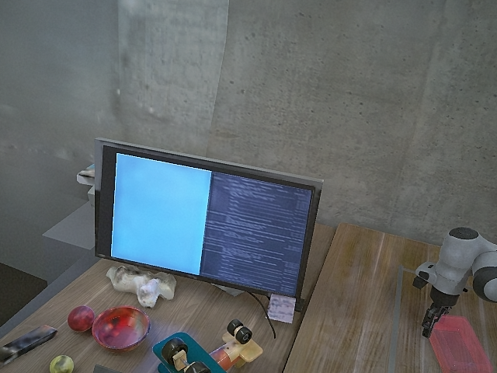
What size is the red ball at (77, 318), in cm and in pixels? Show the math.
Actual span ≈ 7.0 cm
Edges: (67, 318), (94, 318)
Span in the image = 94 - 67 = 27 px
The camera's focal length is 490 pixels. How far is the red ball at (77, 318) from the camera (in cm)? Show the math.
Distance = focal length × actual span / span in the image = 490 × 7.0 / 27 = 127.0 cm
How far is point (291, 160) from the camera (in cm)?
195.7
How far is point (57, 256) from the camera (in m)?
2.015
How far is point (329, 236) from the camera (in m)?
1.945
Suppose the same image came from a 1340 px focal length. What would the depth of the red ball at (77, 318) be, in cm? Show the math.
Distance = focal length × actual span / span in the image = 1340 × 7.0 / 27 = 347.4 cm
